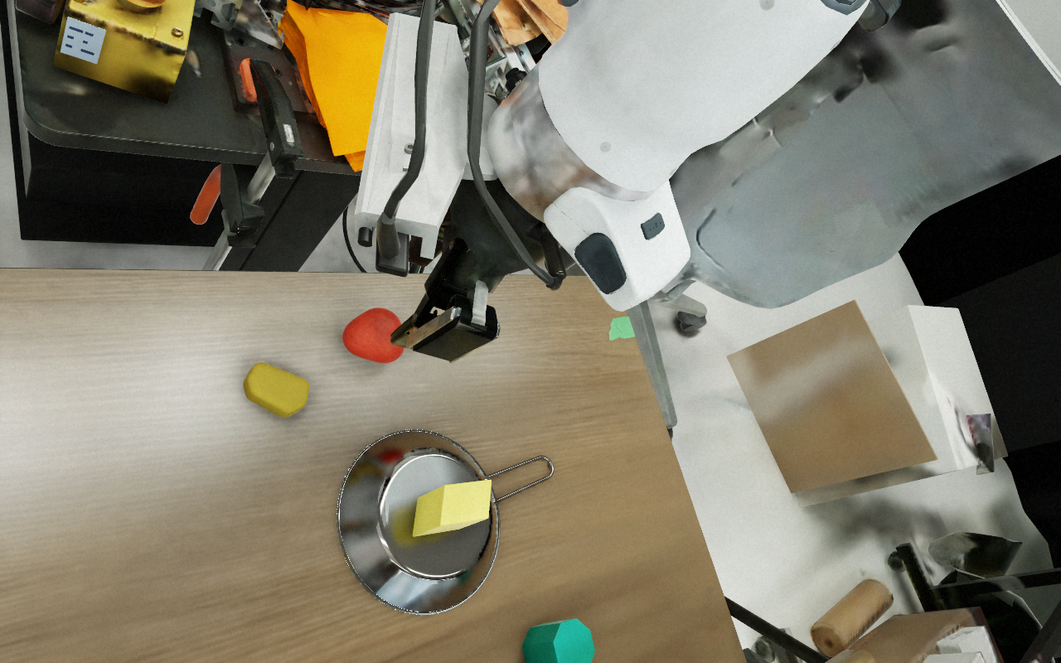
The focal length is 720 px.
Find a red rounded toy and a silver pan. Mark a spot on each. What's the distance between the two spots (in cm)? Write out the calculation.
Red rounded toy: at (376, 335), depth ≈ 53.7 cm
Silver pan: at (443, 581), depth ≈ 50.8 cm
Gap across the image ≈ 18.2 cm
Depth gap = 53.7 − 50.8 = 2.9 cm
Distance = √(gap across the image² + depth gap²) = √(18.2² + 2.9²) = 18.4 cm
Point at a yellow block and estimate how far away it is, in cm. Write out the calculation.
Pixel: (428, 520)
Opposite edges: (415, 513), (489, 500)
Apparent span = √((489 − 415)² + (513 − 500)²) = 75 px
True span ≈ 5.4 cm
Distance from the camera = focal length × true span ÷ apparent span = 720 × 5.4 ÷ 75 = 51.8 cm
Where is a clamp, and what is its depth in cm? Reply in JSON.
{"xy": [237, 186], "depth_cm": 60.7}
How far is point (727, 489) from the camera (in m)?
1.859
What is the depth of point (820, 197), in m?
1.059
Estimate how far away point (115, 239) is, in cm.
107.5
